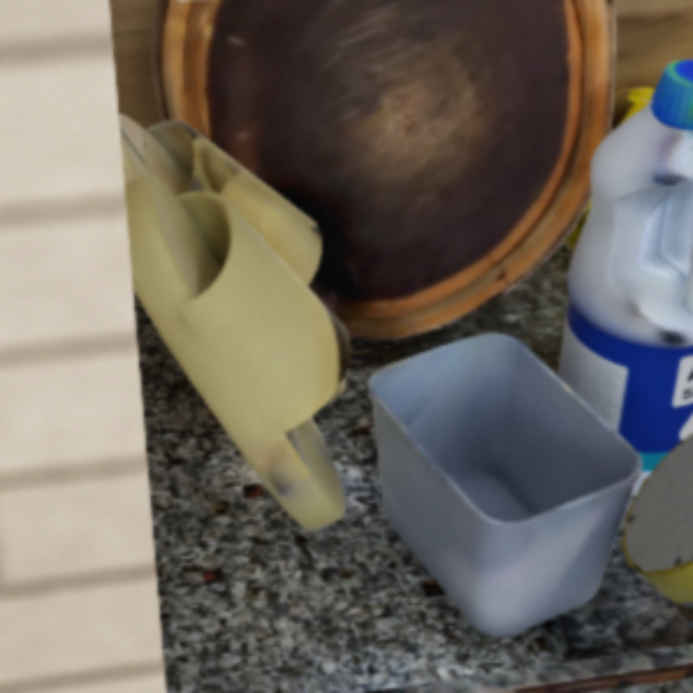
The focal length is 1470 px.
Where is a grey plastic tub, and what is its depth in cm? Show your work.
Location: (471, 429)
Endpoints: (409, 357), (596, 590)
Size in pixels = sqrt((596 - 409)^2 + (590 - 357)^2) = 299 px
True size ≈ 18.3 cm
Distance = focal length * true size / size in pixels = 1470 * 18.3 / 299 = 90.0 cm
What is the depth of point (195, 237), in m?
0.894
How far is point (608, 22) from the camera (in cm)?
106.6
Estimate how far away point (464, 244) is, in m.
1.093
